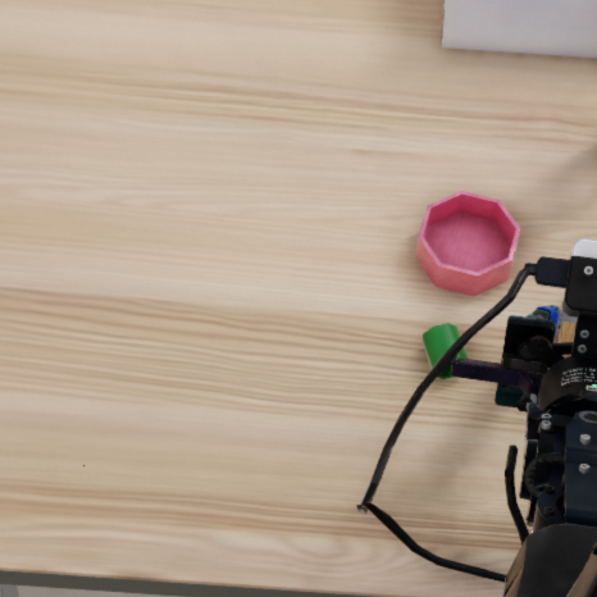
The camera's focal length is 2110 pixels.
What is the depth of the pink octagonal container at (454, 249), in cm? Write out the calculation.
Physical size ≈ 7.1 cm
Edges: (454, 291), (479, 194)
Apparent size = sqrt((479 - 454)^2 + (291 - 194)^2) = 100 px
Depth = focal length * physical size / apparent size = 2110 * 7.1 / 100 = 149.8 cm
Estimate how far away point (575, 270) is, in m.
1.249
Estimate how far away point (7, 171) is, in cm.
147.8
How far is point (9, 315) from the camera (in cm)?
141.2
